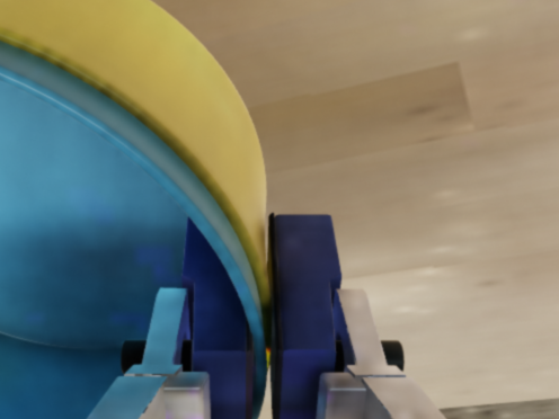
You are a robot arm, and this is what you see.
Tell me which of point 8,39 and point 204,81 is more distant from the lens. Point 204,81
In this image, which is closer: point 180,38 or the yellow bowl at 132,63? The yellow bowl at 132,63
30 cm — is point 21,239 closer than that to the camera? Yes
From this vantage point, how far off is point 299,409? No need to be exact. About 14 cm
